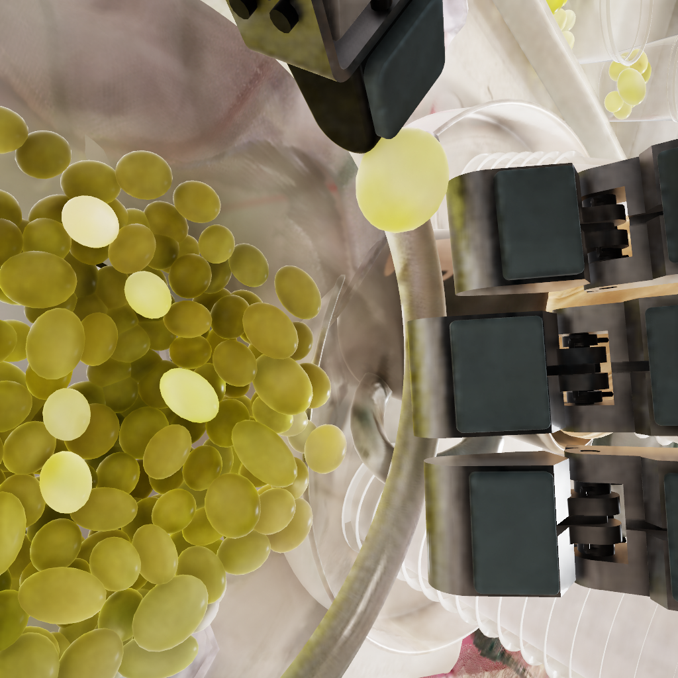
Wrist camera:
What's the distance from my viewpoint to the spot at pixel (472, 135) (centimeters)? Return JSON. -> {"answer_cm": 35.9}
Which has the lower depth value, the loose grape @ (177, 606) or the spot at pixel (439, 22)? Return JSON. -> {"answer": "spot at pixel (439, 22)"}
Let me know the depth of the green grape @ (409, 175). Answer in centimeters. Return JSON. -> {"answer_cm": 10.3}
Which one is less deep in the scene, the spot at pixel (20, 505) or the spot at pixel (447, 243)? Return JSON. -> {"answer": "spot at pixel (20, 505)"}
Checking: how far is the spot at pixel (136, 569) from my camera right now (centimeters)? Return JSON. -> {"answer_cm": 17.1}
